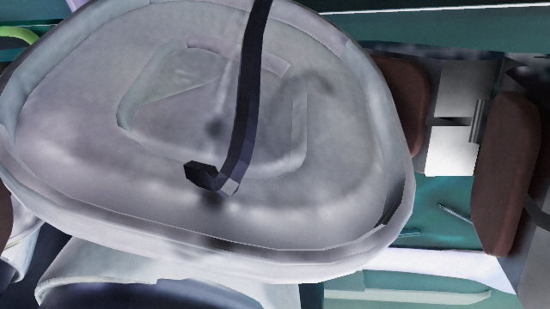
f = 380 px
Q1. Relative to point <357, 84>, how far back does the thin strip @ <397, 295> sit?
[A] 680 millimetres
[B] 370 millimetres
A1. B

Q2. Quick one: point <375, 222> nearer the lens than point <399, 48>?
[A] No
[B] Yes
A2. B

Q3. Which object has the greater depth, point <270, 216> or point <241, 299>?
[A] point <270, 216>
[B] point <241, 299>
A3. B

Q4. Could you figure out which of point <346, 123> and point <405, 201> is farther away?
[A] point <405, 201>
[B] point <346, 123>
A4. B

Q5. What is the Euclidean distance between the thin strip @ <397, 295> and point <357, 84>?
[A] 256 millimetres
[B] 440 millimetres
[C] 149 millimetres
[D] 86 millimetres
A5. B

